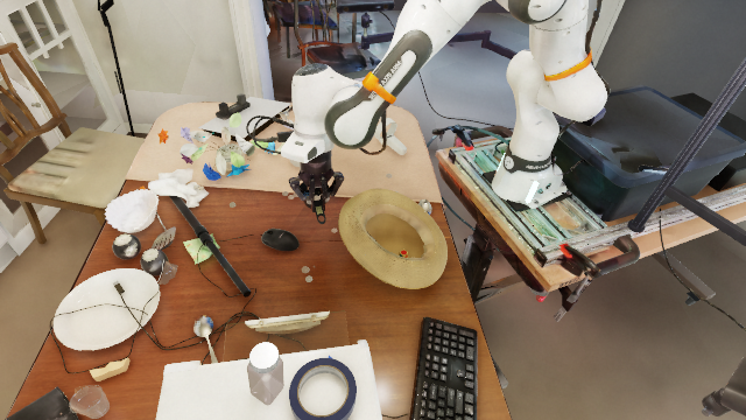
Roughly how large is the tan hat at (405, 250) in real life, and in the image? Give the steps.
Physical size: about 31.4 cm
Edge pixels: (352, 197), (436, 281)
Size in pixels = sqrt((436 - 352)^2 + (281 - 197)^2) = 119 px
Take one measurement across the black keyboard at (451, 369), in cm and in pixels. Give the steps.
Physical size: about 14.1 cm
Edge pixels: (416, 368), (477, 370)
Size in pixels = sqrt((477 - 416)^2 + (370 - 368)^2) = 61 px
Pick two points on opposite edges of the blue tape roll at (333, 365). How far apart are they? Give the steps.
Physical size: about 10.7 cm
Edge pixels: (289, 387), (356, 387)
Size in pixels = 356 - 289 = 67 px
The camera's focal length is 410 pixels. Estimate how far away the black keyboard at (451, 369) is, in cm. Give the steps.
Depth = focal length * physical size / size in pixels = 410 * 14.1 / 61 = 94.8 cm
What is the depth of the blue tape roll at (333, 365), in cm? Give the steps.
Depth = focal length * physical size / size in pixels = 410 * 10.7 / 67 = 65.5 cm
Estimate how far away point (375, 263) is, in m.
1.02
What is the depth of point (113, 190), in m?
1.78
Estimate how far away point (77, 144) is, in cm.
198.9
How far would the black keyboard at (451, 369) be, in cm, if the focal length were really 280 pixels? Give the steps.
Depth = focal length * physical size / size in pixels = 280 * 14.1 / 61 = 64.7 cm
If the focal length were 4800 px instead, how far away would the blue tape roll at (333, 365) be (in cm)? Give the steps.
Depth = focal length * physical size / size in pixels = 4800 * 10.7 / 67 = 766.6 cm
